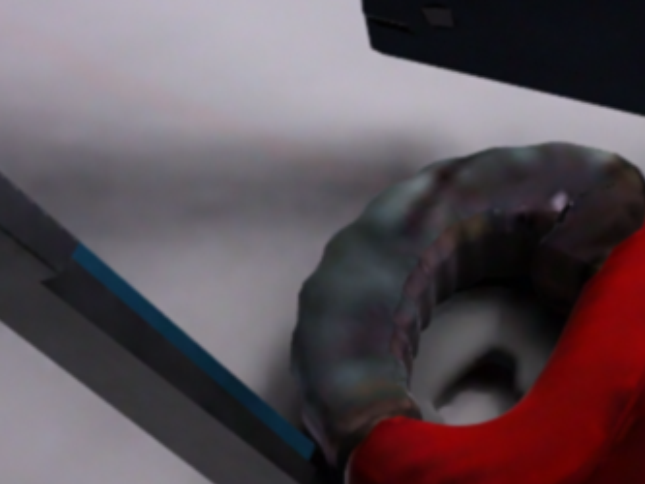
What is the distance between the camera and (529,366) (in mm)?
408

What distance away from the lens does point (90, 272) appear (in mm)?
352

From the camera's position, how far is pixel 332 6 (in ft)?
1.503

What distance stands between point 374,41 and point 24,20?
0.490 ft

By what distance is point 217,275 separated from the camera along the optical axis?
429 millimetres

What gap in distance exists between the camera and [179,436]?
0.370m

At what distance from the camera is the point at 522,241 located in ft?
1.351

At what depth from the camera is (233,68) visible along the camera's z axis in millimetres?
452

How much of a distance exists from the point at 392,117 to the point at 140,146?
0.042 m

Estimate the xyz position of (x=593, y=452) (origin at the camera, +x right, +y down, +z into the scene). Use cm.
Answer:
(3.9, 3.0, 38.2)

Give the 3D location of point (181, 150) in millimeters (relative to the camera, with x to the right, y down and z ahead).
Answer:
(-24, -15, 443)

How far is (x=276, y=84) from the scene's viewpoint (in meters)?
0.449

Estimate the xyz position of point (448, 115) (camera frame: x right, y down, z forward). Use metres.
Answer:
(0.021, -0.021, 0.444)

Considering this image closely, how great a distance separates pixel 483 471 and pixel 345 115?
8.7 cm

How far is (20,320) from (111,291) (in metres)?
0.014

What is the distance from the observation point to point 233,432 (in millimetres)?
361
